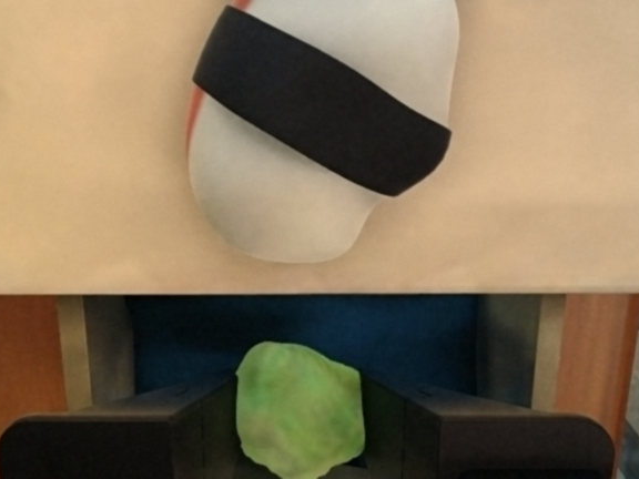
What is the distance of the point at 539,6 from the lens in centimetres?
14.3

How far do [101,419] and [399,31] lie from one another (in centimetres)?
7.6

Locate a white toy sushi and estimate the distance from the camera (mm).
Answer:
(320,100), 107 mm

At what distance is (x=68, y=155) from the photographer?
14.9 centimetres

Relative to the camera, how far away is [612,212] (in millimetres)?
155

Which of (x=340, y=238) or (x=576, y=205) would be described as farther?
(x=576, y=205)

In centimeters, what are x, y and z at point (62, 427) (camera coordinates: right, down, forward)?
(-4.1, 3.0, 12.6)

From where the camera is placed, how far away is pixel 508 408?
137 millimetres

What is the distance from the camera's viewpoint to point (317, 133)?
10.8 cm

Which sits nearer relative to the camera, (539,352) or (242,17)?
(242,17)

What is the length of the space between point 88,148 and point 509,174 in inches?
3.16

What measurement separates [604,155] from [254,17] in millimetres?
76

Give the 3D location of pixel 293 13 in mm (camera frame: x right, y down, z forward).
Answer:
(-4, -32, 111)

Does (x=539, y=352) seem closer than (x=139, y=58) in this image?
No

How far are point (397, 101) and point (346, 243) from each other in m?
0.03

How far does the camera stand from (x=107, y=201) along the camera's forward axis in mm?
151

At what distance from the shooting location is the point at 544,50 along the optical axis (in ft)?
0.48

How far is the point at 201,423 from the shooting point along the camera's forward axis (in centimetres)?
14.7
